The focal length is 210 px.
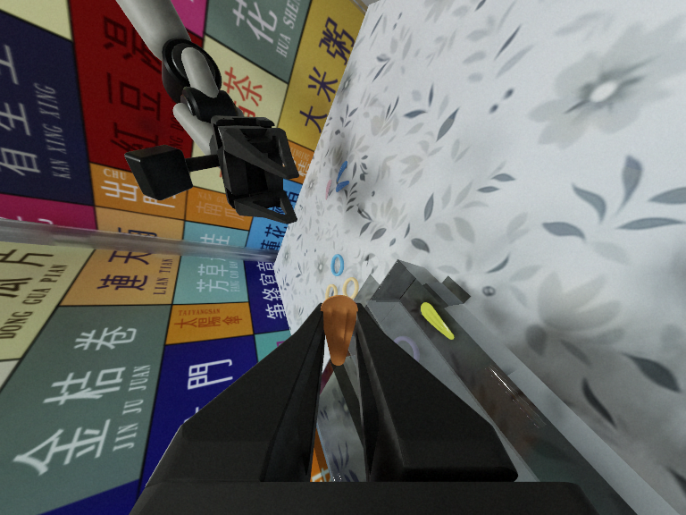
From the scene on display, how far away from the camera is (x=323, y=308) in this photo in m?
0.096

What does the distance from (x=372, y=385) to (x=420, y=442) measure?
0.081ft

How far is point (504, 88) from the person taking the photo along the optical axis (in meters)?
0.201

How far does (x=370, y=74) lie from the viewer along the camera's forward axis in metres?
0.380

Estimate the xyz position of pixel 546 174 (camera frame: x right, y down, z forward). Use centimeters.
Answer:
(16.5, -6.7, 17.0)

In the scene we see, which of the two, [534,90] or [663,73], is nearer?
[663,73]

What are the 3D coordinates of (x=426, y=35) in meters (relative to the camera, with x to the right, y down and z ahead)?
(0.113, -0.302, 0.284)

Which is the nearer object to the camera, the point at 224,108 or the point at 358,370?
the point at 358,370

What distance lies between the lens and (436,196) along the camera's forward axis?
0.249 meters

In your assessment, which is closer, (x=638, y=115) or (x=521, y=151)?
(x=638, y=115)

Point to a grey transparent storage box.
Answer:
[532,421]

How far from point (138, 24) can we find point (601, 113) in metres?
0.475

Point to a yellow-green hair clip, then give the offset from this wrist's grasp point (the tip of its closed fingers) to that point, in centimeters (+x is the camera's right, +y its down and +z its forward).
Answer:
[430, 316], offset (9.7, 3.5, 11.5)

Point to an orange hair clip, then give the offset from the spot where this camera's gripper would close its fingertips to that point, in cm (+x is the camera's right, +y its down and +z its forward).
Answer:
(340, 333), offset (0.0, 0.9, -0.8)

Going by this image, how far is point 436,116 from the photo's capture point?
25.9 cm

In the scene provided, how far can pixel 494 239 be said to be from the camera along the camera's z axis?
195mm

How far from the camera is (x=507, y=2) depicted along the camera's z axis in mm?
206

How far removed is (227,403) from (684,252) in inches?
9.17

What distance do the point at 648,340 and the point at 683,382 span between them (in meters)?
0.022

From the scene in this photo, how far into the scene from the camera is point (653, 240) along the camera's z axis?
127 mm
